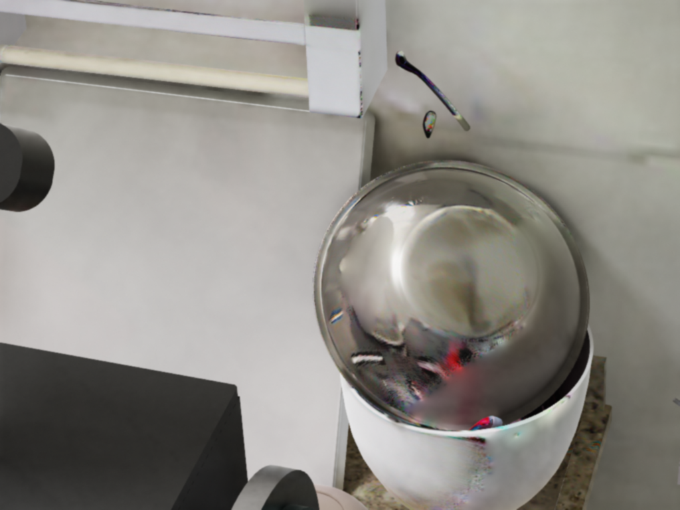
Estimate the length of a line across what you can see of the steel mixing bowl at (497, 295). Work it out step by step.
Physical size ~ 24.5 cm
Opposite edges: (312, 295), (589, 295)
Size in the image = 589 - 312 = 277 px
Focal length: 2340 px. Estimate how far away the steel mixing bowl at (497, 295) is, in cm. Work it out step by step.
Depth = focal length * physical size / size in the image = 2340 * 24.5 / 277 = 207.0 cm
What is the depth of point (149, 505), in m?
1.199
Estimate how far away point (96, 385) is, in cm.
127.7
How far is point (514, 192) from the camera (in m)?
2.047
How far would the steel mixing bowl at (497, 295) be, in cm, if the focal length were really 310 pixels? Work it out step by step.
Depth = focal length * physical size / size in the image = 310 * 24.5 / 277 = 27.4 cm
